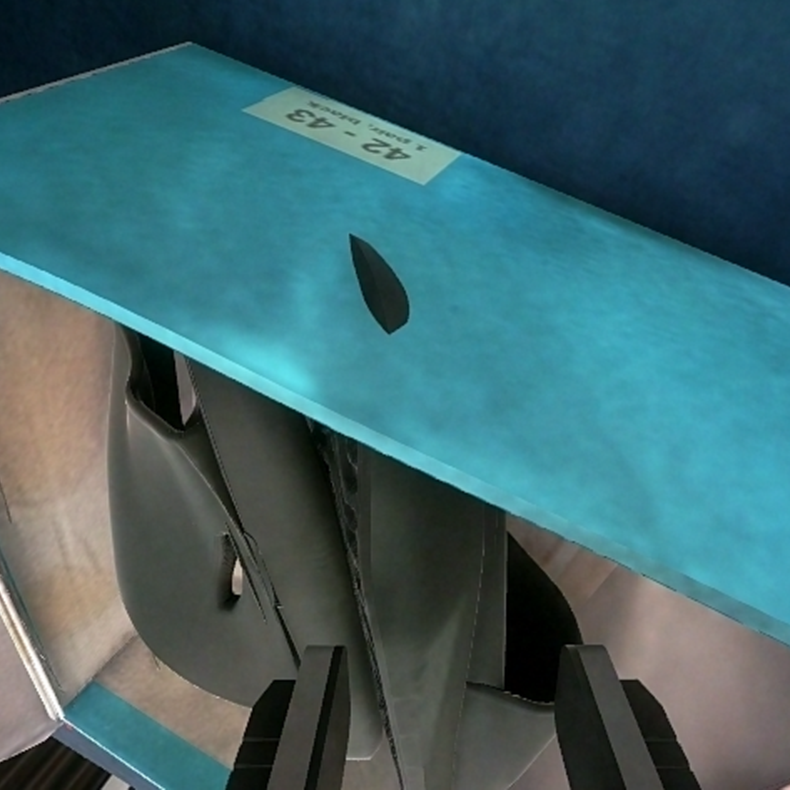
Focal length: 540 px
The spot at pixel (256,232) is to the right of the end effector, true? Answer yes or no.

no

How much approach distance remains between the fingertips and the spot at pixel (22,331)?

77mm

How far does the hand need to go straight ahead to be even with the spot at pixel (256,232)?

40mm

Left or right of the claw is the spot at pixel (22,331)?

left

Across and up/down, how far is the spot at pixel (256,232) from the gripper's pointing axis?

left: 38mm, up: 77mm

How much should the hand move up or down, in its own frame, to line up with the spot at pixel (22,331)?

up: 47mm

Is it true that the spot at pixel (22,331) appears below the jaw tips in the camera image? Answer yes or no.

no

